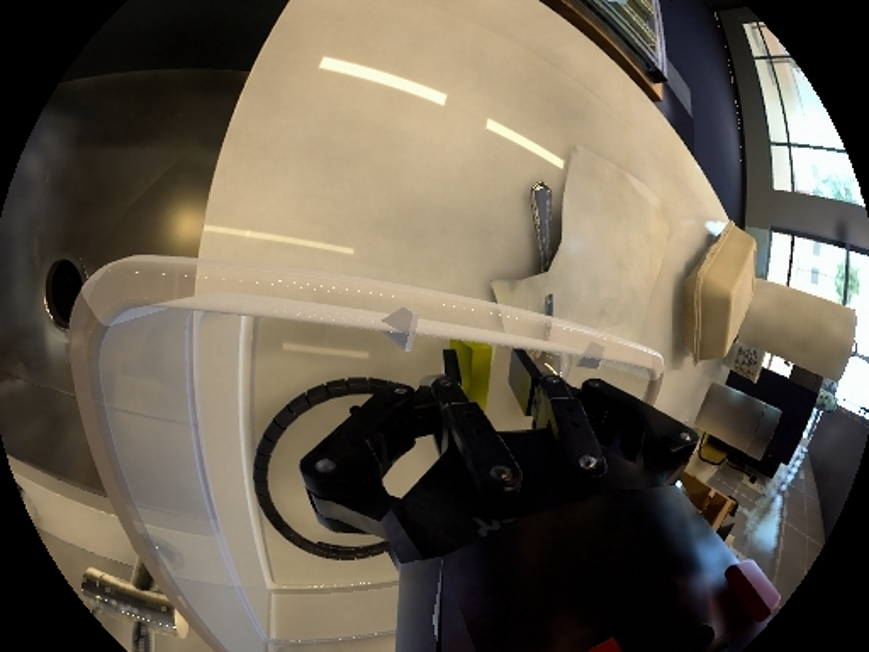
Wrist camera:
Operator: How far left/right must the TCP travel to sit in line with the silver spoon located at (543, 228)?
[A] 5.0cm to the left
[B] 5.0cm to the right
Robot: [B] 5.0cm to the right
Operator: Distance the end effector must still advance to draw level with the tan takeout food container located at (717, 286)?
[A] 10.3cm
[B] 15.7cm
Robot: [A] 10.3cm
Operator: How far do I need to slide sideways to line up with the white paper towel sheet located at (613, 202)?
[A] 13.2cm to the right
[B] 13.2cm to the left
Robot: [A] 13.2cm to the right
Operator: How far is it, along the gripper's heading, from the fingertips to the silver spoon located at (543, 228)?
[A] 5.2cm
[B] 11.2cm
Robot: [A] 5.2cm
Operator: In image terms, is the tan takeout food container located at (717, 286) left of the end effector?
[A] No
[B] Yes
Robot: [A] No
Operator: How far do the fingertips need to slide left or right to match up with the surface at (615, 157)?
[A] 13.8cm to the right
[B] 13.8cm to the left
Robot: [A] 13.8cm to the right
